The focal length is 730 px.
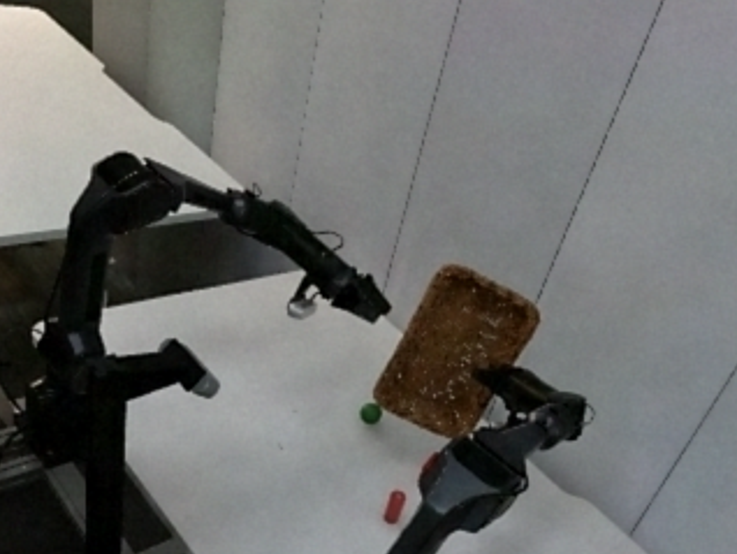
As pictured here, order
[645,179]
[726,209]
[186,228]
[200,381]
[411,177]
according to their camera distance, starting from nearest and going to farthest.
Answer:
[200,381]
[726,209]
[645,179]
[411,177]
[186,228]

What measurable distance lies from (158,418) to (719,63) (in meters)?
1.117

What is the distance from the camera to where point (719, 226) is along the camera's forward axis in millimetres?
1105

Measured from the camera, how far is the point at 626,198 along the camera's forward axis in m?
1.233

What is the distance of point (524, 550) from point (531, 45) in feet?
3.006

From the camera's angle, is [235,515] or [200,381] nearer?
[200,381]

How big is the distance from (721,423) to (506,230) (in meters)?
0.560

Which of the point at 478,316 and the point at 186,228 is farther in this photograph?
the point at 186,228

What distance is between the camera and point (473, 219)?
152.0 centimetres

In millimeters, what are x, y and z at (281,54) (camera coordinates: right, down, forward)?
(-198, -541, 1940)

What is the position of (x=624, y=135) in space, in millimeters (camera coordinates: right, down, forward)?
(436, -241, 1219)

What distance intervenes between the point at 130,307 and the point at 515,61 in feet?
3.053

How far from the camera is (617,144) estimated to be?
4.044 feet

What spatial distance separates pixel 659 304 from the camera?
1.211m

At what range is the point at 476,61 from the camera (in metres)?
1.440

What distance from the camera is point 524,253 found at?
1.430 m

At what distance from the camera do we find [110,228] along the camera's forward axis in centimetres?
105.3
